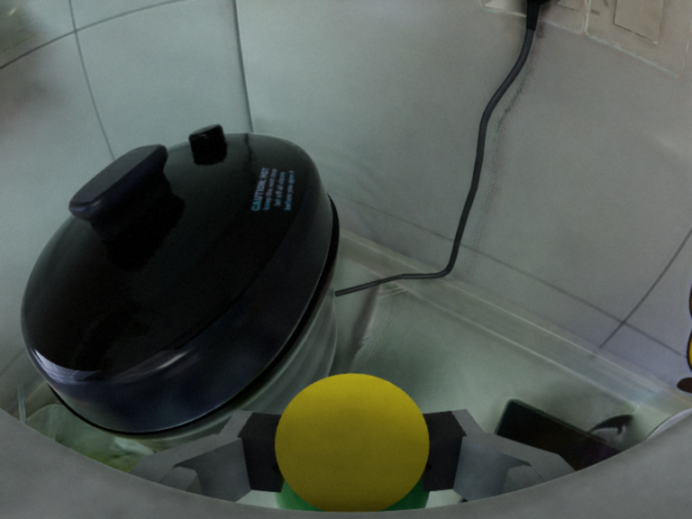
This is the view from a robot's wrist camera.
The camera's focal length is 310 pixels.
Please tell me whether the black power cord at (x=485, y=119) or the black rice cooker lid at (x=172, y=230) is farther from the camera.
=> the black power cord
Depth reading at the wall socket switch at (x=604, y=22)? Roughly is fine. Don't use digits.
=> thirteen centimetres
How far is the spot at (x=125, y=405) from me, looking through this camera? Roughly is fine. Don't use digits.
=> twelve centimetres
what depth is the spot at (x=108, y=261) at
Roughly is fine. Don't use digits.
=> sixteen centimetres
